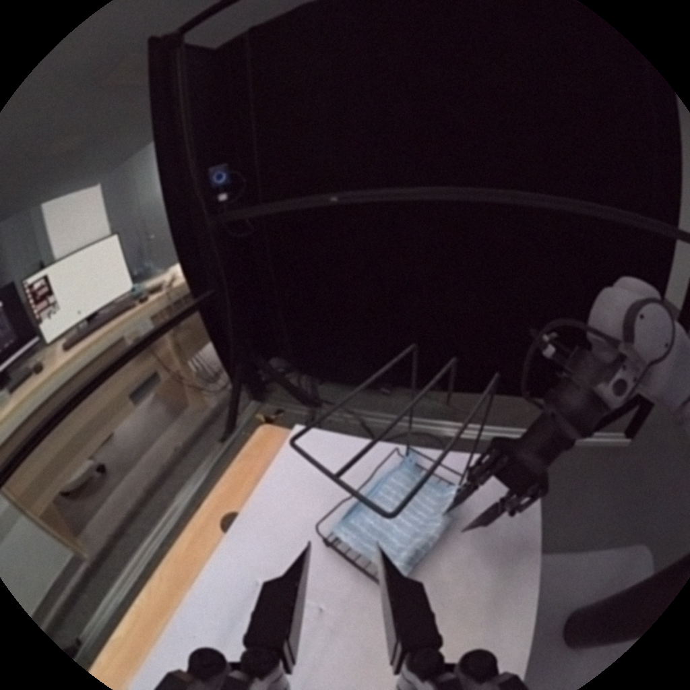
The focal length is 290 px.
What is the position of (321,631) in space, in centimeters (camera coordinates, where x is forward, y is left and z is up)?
(24.4, 3.2, -37.9)

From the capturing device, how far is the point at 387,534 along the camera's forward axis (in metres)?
0.33

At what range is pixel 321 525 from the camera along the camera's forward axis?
394mm

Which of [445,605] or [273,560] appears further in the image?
[273,560]

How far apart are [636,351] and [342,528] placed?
393 mm

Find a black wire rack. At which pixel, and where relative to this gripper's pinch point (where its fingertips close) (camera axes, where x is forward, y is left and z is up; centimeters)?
(358, 496), offset (7.3, -1.0, -1.7)

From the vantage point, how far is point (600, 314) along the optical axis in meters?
0.20

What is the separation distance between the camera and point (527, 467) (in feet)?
0.80

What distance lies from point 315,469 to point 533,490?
0.37 metres

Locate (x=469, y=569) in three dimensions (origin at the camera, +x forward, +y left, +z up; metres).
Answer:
(0.292, -0.176, -0.319)

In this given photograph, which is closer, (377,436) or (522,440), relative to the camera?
(377,436)

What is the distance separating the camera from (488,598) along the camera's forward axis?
24.6cm

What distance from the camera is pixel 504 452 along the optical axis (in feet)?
0.84

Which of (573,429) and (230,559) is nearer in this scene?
(573,429)

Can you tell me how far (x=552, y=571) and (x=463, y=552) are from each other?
1.623 ft

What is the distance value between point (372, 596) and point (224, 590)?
8.77 inches

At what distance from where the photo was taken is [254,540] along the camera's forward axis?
14.67 inches

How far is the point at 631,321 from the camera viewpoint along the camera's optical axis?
152 millimetres
